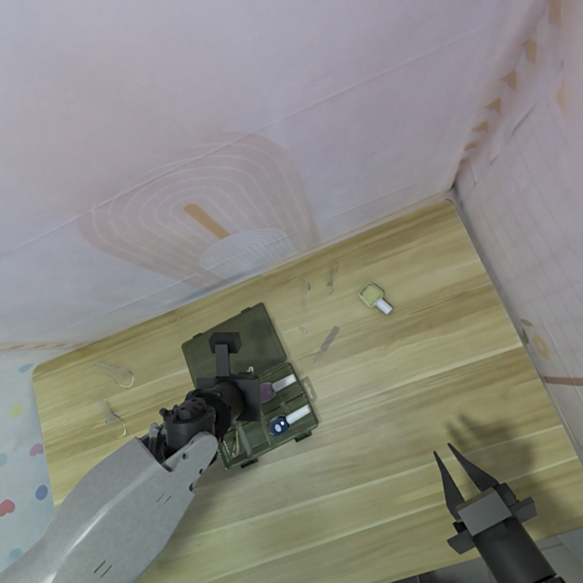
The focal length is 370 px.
Operator: Along the viewing direction, how far away is the yellow-green nail polish bottle at pixel (370, 293)? In metres, please. Leave out the unit.
Robot: 0.687
Operator: What's the camera depth reading for the navy nail polish bottle at pixel (279, 425)? In metres, please. Leave out the unit.
Robot: 0.686
Operator: Depth of the spot at (452, 493) minus depth of the spot at (144, 530)? In metres, please. Leave out the unit.
Robot: 0.060
Operator: Tell me the distance between the camera and the spot at (240, 394). In metres, please. Leave out the unit.
Robot: 0.549
Operator: Depth of the spot at (82, 496) from the viewer? In metres, please. Leave out the unit.
Robot: 0.383
Operator: What distance is the spot at (120, 516) from the camera at? In metres, please. Leave out the unit.
Robot: 0.358
